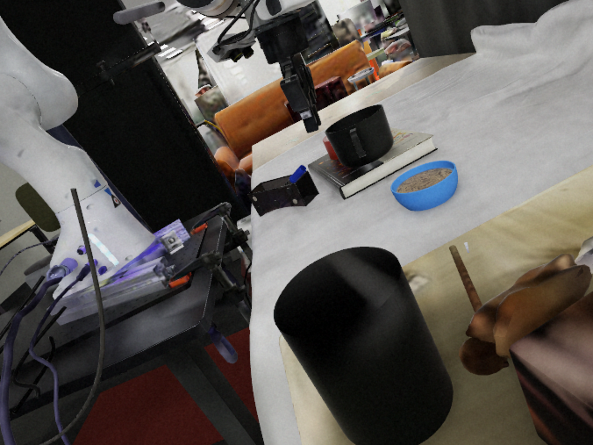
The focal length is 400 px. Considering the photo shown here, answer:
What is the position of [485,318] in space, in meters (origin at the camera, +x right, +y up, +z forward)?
(0.118, -0.060, 0.250)

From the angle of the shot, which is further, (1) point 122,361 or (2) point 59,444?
(2) point 59,444

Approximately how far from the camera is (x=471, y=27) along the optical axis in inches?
55.99

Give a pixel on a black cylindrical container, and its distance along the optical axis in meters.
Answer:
(377,378), 0.201 meters

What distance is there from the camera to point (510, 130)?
2.274 ft

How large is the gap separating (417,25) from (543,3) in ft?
2.761

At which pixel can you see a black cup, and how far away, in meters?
[375, 139], 0.783 meters

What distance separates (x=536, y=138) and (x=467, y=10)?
0.996m

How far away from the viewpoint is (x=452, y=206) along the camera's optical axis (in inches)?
22.33

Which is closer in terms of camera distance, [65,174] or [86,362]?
[86,362]

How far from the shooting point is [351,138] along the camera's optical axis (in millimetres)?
751

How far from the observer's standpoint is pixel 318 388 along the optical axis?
8.79 inches

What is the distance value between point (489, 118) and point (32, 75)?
858mm

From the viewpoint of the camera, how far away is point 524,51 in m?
1.065

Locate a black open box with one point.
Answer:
(261, 197)

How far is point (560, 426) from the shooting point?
168 millimetres

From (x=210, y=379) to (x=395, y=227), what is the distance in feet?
1.980

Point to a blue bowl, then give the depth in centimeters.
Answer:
(433, 188), 56.4 centimeters

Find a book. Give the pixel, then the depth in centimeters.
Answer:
(343, 180), 80.1 centimeters

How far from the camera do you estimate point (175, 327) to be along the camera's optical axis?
0.599 meters

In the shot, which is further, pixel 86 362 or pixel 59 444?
pixel 59 444

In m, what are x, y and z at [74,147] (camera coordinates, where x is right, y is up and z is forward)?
(-0.408, 0.137, 0.745)
